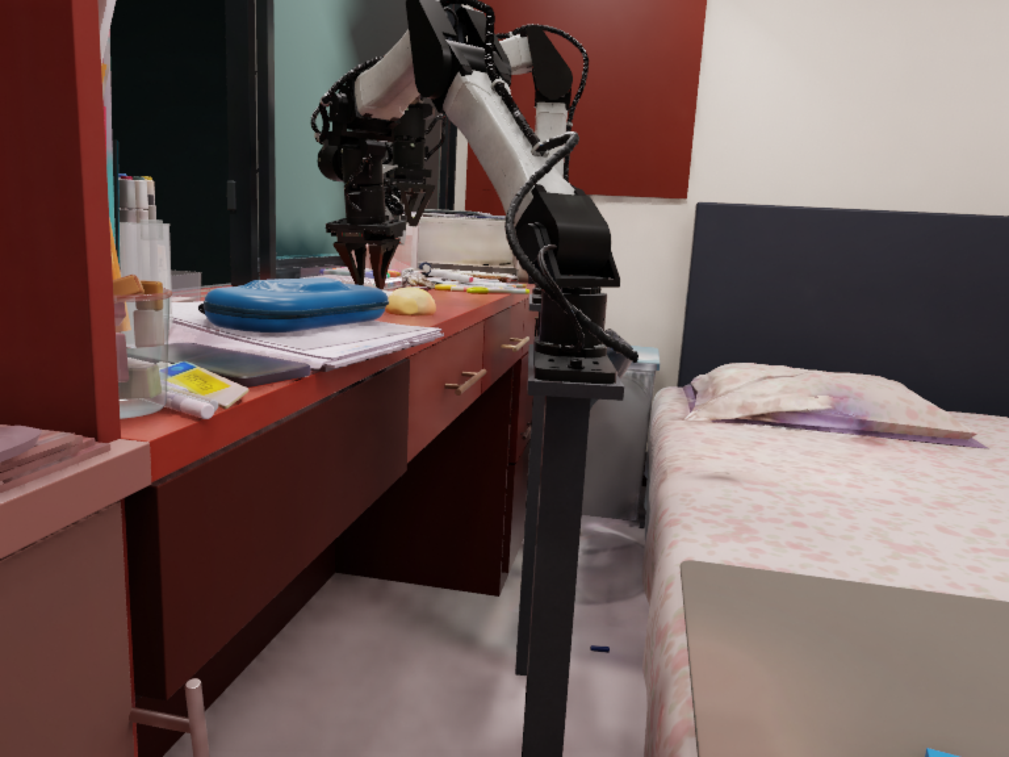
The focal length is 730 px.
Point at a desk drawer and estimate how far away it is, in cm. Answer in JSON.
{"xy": [497, 354], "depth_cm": 139.5}
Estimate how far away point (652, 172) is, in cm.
245.0
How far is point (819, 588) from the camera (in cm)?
96.3
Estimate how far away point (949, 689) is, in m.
0.755
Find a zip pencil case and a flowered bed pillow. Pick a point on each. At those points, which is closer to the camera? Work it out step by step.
Zip pencil case: at (291, 310), depth ≈ 69.1 cm
Flowered bed pillow: at (719, 389), depth ≈ 192.1 cm
Depths: 69.1 < 192.1
Closer: zip pencil case
